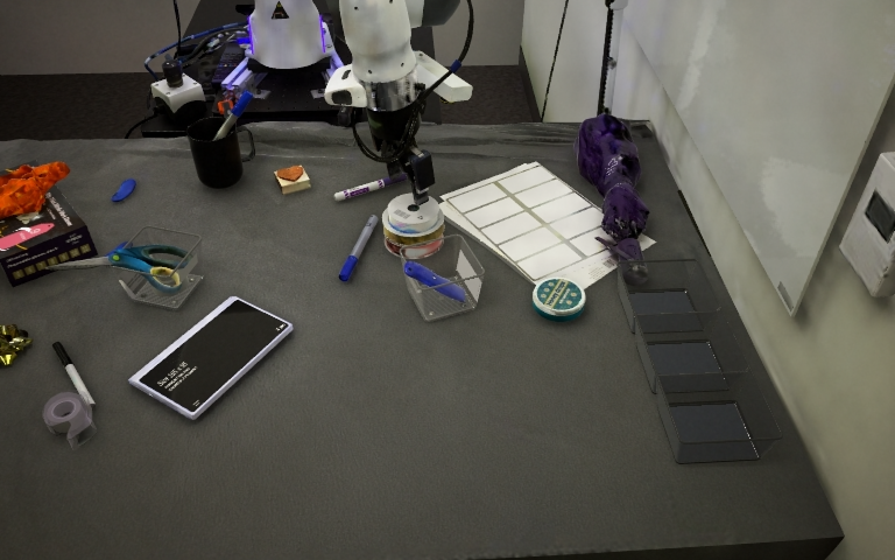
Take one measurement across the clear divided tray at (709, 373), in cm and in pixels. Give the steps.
Real size ~ 12.9 cm
Edges: (646, 375), (738, 343)
Apparent size = sqrt((738 - 646)**2 + (375 - 343)**2) = 97 px
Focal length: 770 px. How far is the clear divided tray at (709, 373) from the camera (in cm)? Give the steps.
Distance = focal length * real size / apparent size = 770 * 12.9 / 97 = 102.4 cm
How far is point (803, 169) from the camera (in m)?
0.891
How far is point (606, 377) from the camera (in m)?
1.040
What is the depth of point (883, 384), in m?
0.786
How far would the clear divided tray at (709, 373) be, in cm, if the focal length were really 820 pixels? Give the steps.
Distance = focal length * real size / apparent size = 820 * 12.9 / 97 = 109.1 cm
